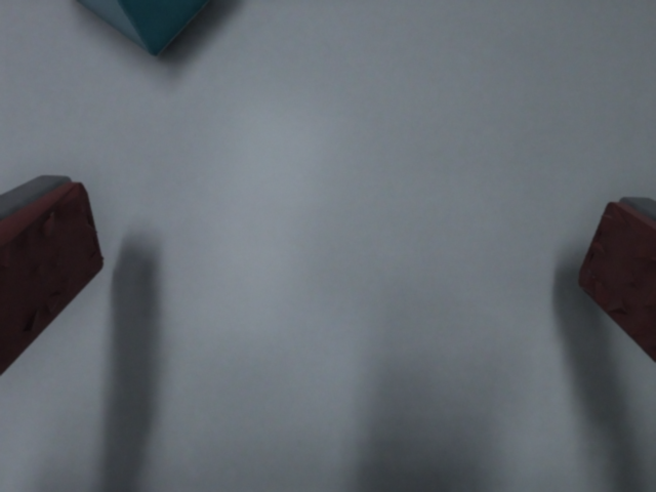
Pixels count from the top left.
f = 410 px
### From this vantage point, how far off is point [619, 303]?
65 millimetres.

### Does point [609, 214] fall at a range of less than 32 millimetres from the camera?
No.

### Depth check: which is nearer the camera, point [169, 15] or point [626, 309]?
Point [626, 309].

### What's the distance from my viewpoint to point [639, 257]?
62 millimetres.

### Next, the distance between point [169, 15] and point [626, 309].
108 millimetres.

